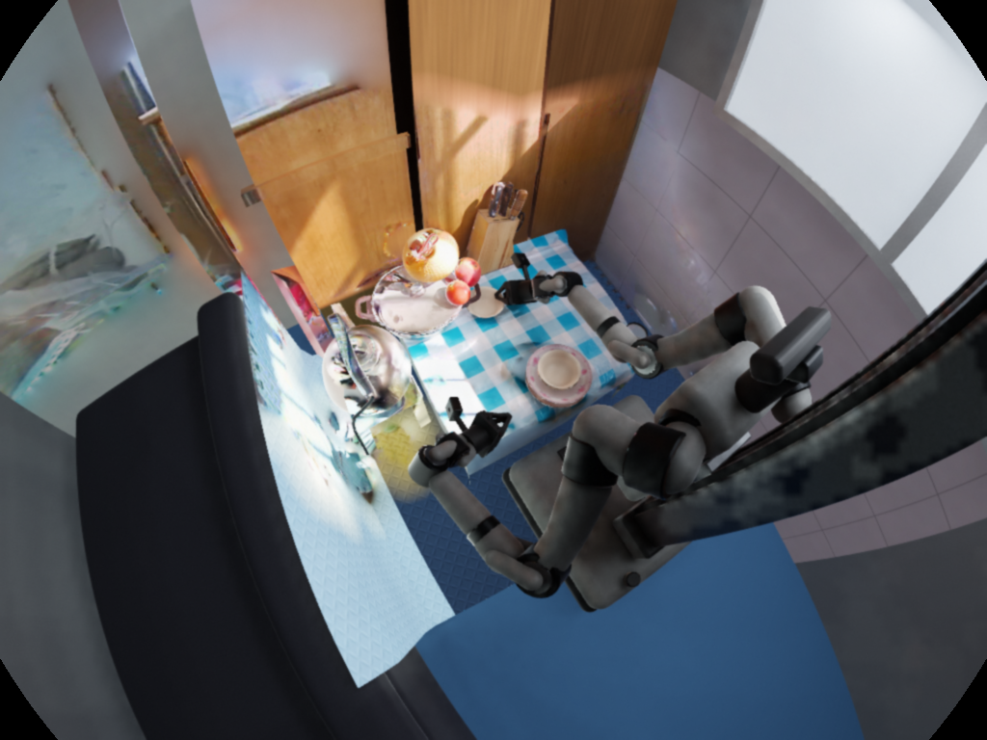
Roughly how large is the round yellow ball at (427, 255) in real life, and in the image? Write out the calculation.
Physical size ≈ 14.9 cm
Endpoints: (402, 255), (458, 255)
Size in pixels = 458 − 402 = 56 px
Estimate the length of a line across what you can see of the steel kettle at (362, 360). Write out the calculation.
Physical size ≈ 23.5 cm
Endpoints: (323, 356), (411, 367)
Size in pixels = √((411 − 323)² + (367 − 356)²) = 89 px
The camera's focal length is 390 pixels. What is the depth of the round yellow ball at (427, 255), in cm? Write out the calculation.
Depth = focal length × physical size ÷ size in pixels = 390 × 14.9 ÷ 56 = 103.8 cm
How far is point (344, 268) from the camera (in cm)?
102.7
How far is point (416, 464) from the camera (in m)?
0.701
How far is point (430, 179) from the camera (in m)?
0.897
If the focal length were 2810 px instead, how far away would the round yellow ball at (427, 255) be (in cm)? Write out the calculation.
Depth = focal length × physical size ÷ size in pixels = 2810 × 14.9 ÷ 56 = 747.7 cm
